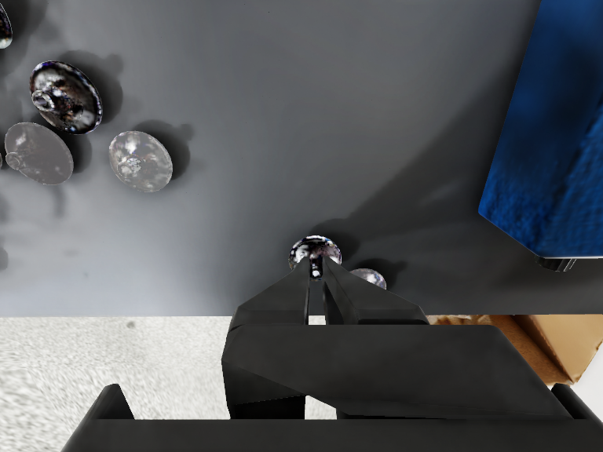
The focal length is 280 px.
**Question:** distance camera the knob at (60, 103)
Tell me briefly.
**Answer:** 117 millimeters from the camera.

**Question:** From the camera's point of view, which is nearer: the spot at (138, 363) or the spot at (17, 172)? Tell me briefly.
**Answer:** Should be the spot at (17, 172).

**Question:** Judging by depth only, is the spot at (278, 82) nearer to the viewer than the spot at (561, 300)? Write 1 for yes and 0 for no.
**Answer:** 1

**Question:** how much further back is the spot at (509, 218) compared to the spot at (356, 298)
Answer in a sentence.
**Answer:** I'd say 43 millimeters.

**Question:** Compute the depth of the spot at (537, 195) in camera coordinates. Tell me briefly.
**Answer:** Estimated at 112 millimeters.

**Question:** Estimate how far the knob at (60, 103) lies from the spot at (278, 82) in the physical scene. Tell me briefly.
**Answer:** Looks like 93 millimeters.

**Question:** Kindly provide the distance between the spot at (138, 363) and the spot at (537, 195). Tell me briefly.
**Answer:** Roughly 1667 millimeters.

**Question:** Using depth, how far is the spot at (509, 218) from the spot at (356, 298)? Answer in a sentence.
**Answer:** The distance is about 93 millimeters.

